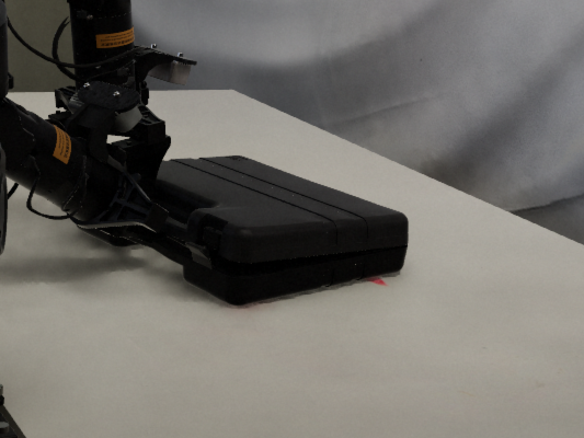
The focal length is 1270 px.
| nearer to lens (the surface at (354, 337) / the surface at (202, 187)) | surface at (354, 337) |
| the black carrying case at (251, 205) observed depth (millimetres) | 1158 |
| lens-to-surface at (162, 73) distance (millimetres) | 1231 |
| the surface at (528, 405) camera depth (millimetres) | 933 |
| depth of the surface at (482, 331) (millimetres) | 1078 |
